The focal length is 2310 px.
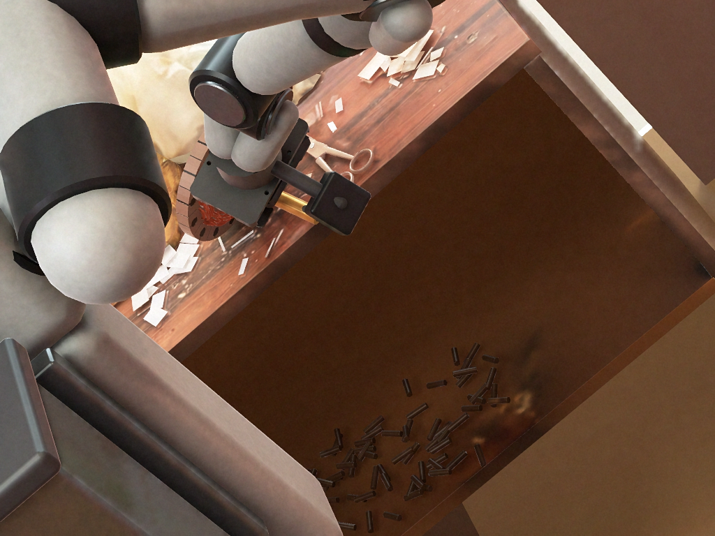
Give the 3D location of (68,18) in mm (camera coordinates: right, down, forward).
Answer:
(-182, -157, 1450)

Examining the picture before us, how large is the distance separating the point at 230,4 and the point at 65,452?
1.057ft

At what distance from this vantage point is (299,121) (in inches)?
78.01

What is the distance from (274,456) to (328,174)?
1.340 ft

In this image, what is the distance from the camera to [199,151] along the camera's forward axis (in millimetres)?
2047

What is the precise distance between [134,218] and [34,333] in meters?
0.123

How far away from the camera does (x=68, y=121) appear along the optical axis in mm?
1388

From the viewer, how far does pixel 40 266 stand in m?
1.428

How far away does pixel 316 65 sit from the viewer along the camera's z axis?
171.7 cm

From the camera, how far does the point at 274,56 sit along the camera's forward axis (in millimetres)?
1733

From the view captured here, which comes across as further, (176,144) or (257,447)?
(176,144)

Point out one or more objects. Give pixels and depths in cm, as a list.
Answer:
- metal scissors (320, 153): 213.1 cm

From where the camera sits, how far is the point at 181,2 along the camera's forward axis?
1477 mm

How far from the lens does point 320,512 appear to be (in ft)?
5.261

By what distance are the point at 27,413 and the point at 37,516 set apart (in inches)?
2.36

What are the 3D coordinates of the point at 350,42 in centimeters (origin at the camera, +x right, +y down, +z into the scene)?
(-0.5, -16.3, 166.6)

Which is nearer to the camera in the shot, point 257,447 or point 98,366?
point 98,366

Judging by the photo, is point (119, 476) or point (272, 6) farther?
point (272, 6)
